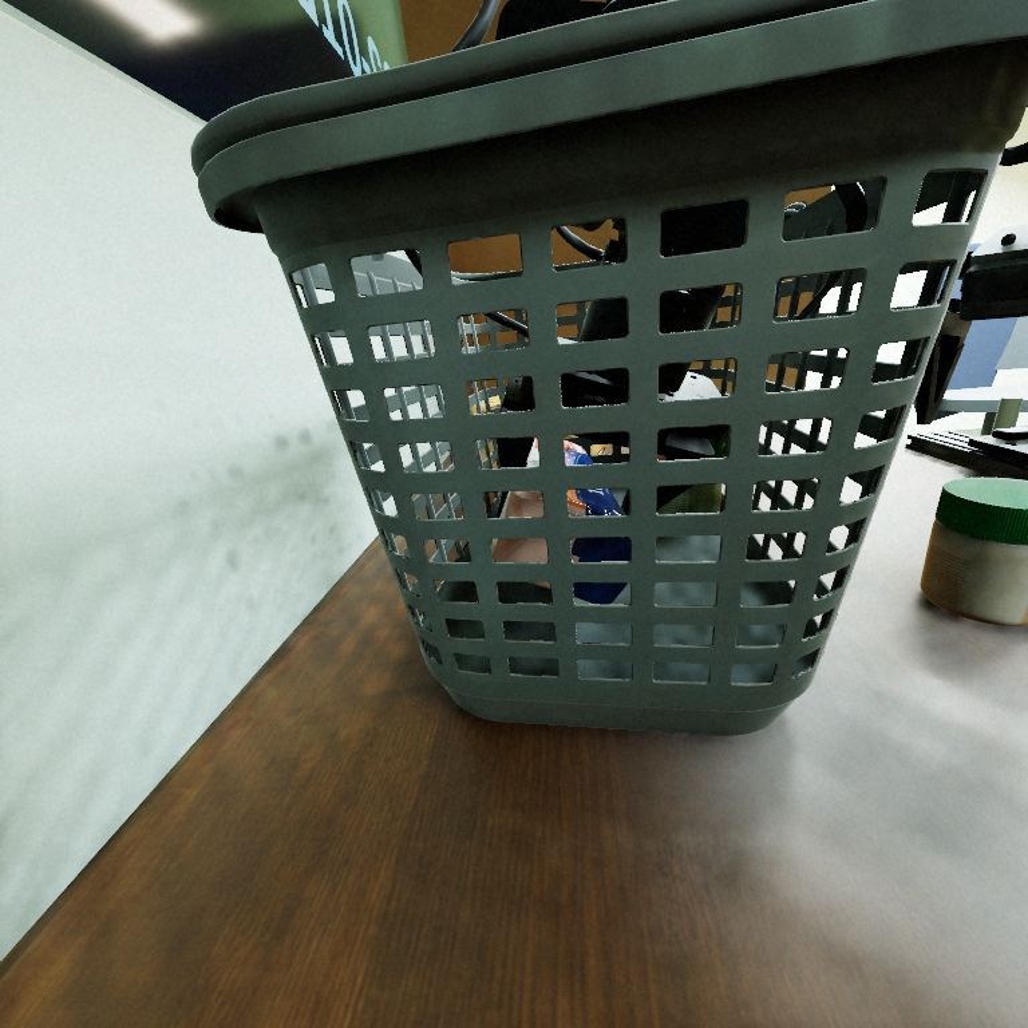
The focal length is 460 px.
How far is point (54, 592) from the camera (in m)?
0.211
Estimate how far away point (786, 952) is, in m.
0.163
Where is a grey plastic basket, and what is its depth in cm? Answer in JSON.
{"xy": [574, 149], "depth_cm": 13.6}
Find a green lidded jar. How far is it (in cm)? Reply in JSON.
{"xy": [996, 586], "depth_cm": 29.8}
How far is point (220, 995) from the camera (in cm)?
16.7
